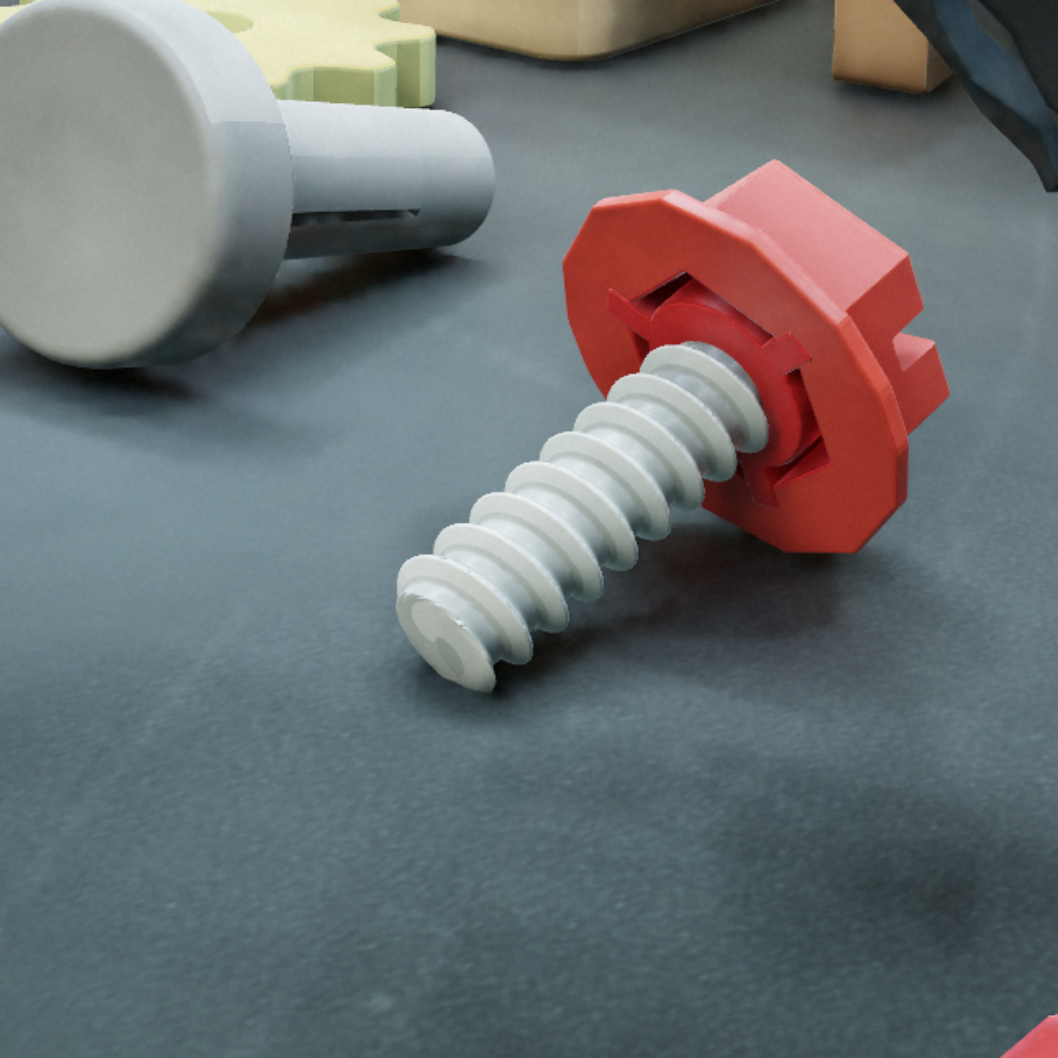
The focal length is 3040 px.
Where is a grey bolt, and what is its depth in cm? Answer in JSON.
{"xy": [61, 197], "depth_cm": 27.3}
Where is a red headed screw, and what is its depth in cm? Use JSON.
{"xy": [694, 317], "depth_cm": 24.2}
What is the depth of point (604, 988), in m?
0.193
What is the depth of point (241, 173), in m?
0.267
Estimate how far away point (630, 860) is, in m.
0.208
